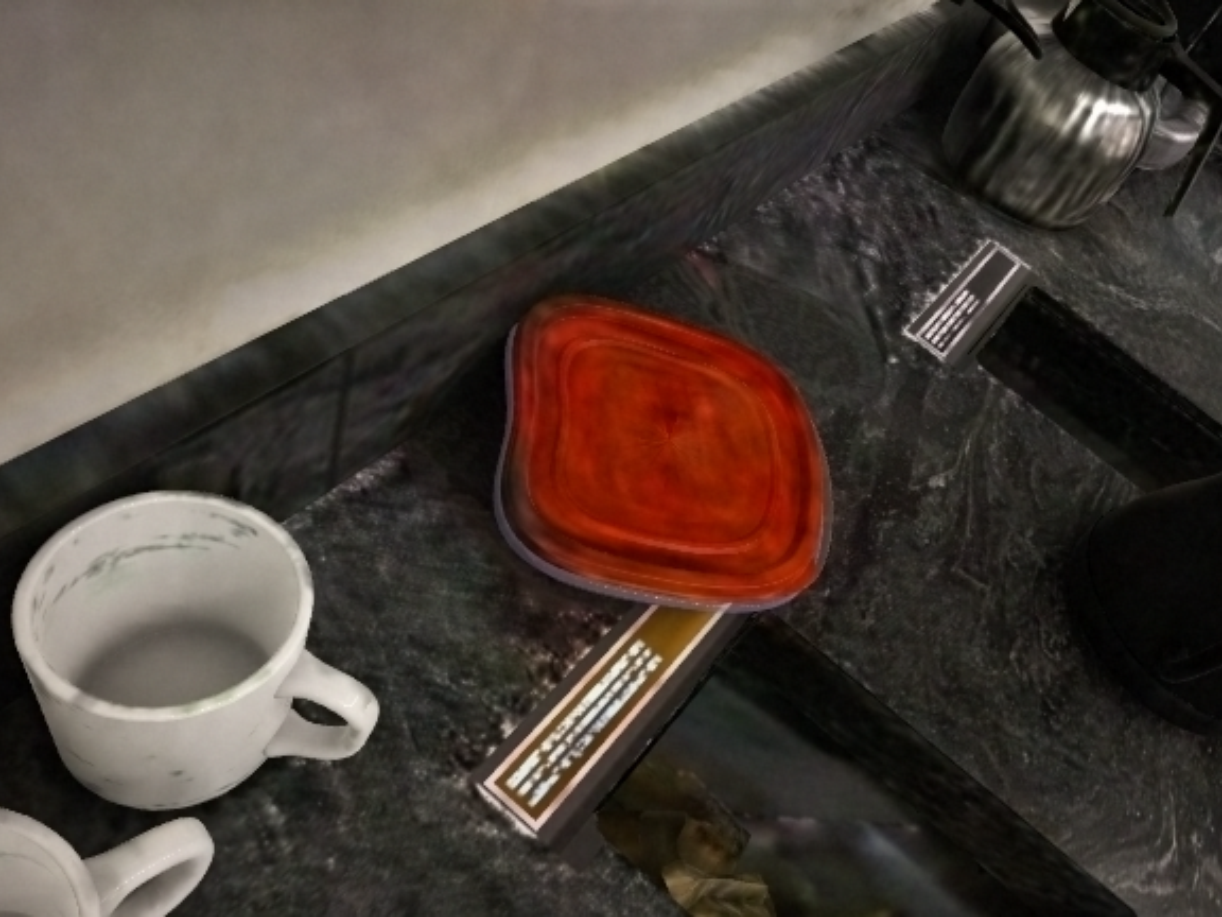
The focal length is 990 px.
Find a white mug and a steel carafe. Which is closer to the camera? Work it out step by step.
White mug: at (164, 610), depth ~ 37.0 cm
Steel carafe: at (1027, 139), depth ~ 81.0 cm
Depths: 37.0 < 81.0
Closer to the camera: white mug
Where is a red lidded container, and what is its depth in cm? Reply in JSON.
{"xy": [612, 589], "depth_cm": 42.4}
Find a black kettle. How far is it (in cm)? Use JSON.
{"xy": [1216, 650], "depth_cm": 46.1}
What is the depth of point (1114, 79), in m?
0.789
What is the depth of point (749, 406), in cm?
52.0
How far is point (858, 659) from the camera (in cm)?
50.7
